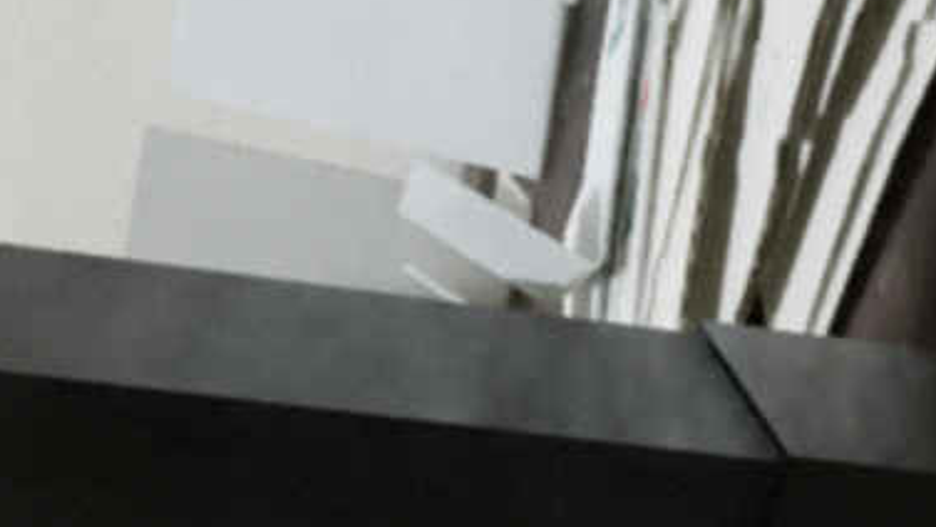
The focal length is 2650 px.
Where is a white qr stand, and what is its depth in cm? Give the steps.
Location: (353, 16)
Edge pixels: (179, 6), (566, 71)
Apparent size = sqrt((566 - 179)^2 + (71 - 6)^2) = 392 px
Actual size: about 20.4 cm
Depth = focal length * actual size / apparent size = 2650 * 20.4 / 392 = 137.9 cm
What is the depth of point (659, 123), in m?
1.10
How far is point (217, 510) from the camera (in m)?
0.51
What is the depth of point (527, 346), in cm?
56.2
